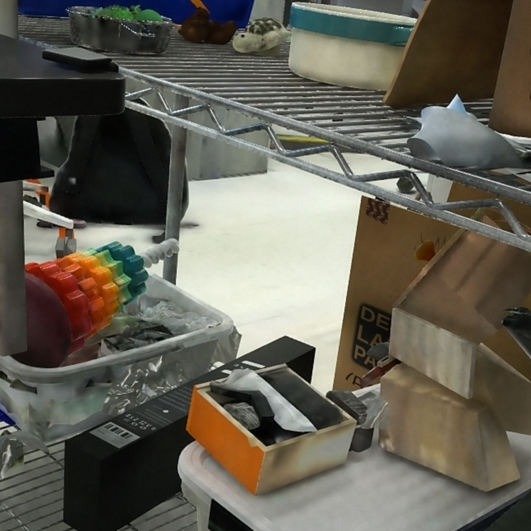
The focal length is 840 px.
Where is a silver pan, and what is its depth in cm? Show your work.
Location: (134, 39)
Edge pixels: (69, 24), (170, 38)
Apparent span = √((170 - 69)² + (38 - 24)²) = 102 px
Physical span ≈ 8.9 cm
Depth = focal length × physical span / apparent span = 840 × 8.9 / 102 = 73.3 cm
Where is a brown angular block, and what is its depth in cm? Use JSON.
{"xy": [467, 413], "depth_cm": 91.7}
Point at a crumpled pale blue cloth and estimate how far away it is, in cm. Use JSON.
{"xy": [454, 131], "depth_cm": 45.5}
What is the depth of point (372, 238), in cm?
154.8
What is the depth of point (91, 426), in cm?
124.7
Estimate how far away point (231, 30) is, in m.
0.919
